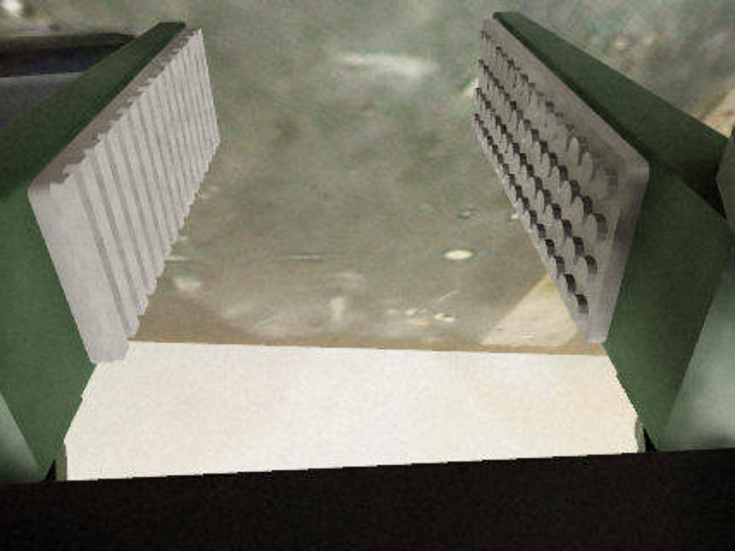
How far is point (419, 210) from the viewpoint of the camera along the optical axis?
231 mm

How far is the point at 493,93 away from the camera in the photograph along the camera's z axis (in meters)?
0.101

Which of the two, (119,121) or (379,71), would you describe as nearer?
(119,121)

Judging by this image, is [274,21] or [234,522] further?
[274,21]

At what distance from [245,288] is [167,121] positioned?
0.631 feet

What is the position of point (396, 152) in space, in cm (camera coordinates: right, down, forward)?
(1.0, -4.1, 20.0)

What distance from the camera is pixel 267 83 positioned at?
0.560 feet

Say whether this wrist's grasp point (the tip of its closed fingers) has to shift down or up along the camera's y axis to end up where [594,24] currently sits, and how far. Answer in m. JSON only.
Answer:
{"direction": "up", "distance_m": 0.030}

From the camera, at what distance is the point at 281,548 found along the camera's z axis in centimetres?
2.4

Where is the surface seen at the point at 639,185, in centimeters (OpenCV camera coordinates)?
(2.5, -0.8, 5.6)

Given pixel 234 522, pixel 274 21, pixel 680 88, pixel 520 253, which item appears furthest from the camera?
pixel 520 253

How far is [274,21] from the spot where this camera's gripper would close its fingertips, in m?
0.049

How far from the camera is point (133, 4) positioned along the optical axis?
14.6 centimetres

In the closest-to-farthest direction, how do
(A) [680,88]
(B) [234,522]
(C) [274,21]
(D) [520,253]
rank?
1. (B) [234,522]
2. (C) [274,21]
3. (A) [680,88]
4. (D) [520,253]

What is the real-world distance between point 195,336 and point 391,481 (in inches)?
12.05

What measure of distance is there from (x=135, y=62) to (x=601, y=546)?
0.085 m

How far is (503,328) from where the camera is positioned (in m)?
0.336

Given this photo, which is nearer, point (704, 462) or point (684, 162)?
point (704, 462)

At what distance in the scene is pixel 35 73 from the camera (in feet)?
0.487

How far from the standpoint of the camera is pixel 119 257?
69 mm

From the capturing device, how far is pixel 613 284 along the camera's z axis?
0.203 ft

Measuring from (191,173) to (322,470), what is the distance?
0.268 ft

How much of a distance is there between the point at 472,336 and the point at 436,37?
0.698 ft

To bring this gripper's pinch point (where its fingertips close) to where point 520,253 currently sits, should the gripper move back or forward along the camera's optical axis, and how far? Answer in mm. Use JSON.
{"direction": "forward", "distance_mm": 149}

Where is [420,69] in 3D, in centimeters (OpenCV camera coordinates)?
(1.5, -5.9, 17.0)

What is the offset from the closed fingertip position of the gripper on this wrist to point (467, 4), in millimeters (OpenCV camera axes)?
(30, -31, 36)

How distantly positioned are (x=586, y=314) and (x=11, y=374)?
0.185ft
